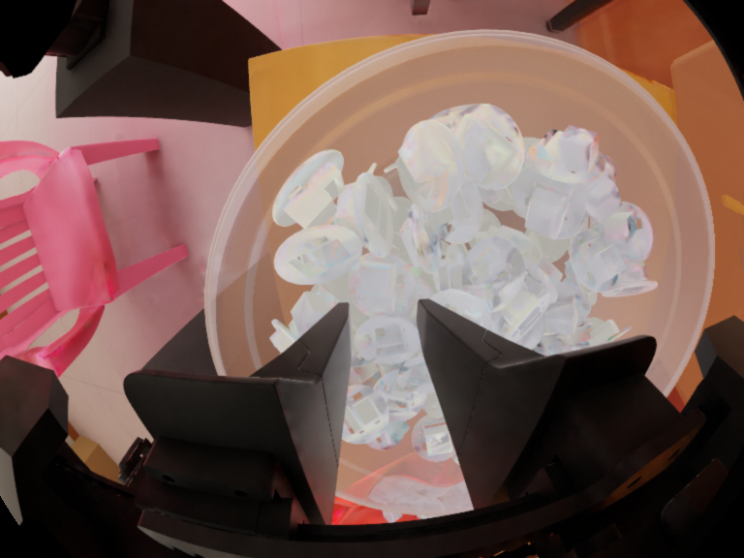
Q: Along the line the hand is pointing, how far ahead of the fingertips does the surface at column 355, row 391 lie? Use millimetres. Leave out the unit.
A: 24
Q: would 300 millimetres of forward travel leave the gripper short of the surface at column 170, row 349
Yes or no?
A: No.
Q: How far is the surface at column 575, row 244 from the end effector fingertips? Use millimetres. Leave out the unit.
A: 103
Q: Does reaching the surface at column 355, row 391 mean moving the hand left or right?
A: left
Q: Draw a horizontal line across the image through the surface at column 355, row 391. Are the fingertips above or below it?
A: Above.
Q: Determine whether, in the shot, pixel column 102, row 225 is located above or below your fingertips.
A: Above.
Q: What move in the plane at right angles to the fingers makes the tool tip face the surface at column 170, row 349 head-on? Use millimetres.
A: 266 left, 162 down
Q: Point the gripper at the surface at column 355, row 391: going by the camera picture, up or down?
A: down
